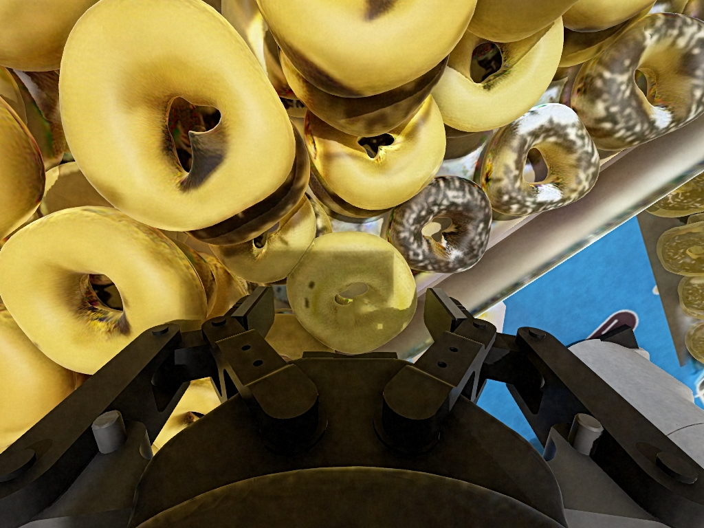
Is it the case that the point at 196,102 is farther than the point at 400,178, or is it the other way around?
the point at 400,178

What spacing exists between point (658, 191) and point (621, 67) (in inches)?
2.88

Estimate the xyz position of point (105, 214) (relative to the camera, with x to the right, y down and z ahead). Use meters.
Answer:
(-0.096, -0.019, 0.102)

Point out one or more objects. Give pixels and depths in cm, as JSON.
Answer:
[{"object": "yellow donut", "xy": [385, 263], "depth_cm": 14.9}]

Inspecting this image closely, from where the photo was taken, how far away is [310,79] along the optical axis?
0.095m

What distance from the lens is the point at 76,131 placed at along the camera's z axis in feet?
0.274

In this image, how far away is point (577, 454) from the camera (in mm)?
60

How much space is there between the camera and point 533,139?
16.3 cm

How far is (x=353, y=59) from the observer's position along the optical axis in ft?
0.282

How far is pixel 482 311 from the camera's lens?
0.163 m

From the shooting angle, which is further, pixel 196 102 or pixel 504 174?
pixel 504 174

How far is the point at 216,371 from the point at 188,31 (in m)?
0.112

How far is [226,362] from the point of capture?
0.073 meters

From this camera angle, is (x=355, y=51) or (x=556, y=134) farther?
(x=556, y=134)

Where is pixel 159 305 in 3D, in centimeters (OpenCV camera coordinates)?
(-7.6, 1.6, 10.3)

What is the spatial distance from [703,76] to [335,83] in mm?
215

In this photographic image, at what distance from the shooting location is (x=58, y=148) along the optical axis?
15.0cm
